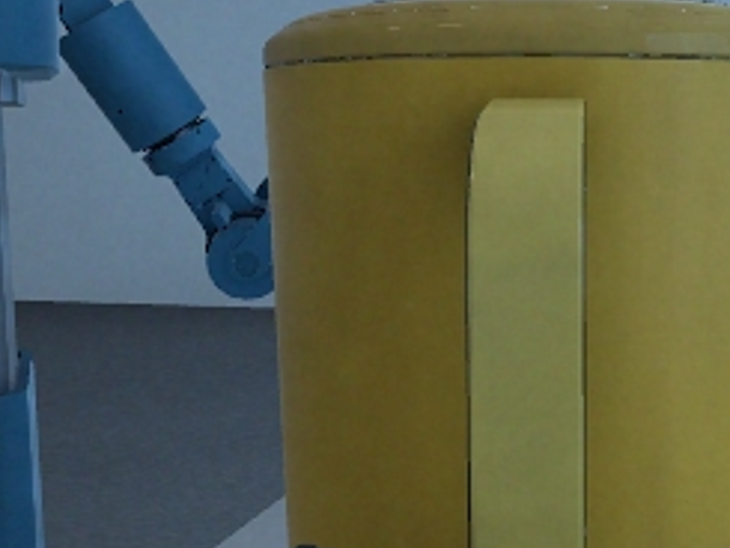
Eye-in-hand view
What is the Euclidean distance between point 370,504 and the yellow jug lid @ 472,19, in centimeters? 10.9
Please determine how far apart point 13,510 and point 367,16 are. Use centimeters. 50.7
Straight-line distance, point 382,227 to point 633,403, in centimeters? 6.5
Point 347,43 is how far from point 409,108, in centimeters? 2.1
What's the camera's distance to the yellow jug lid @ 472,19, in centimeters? 22.1
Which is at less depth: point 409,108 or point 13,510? point 409,108
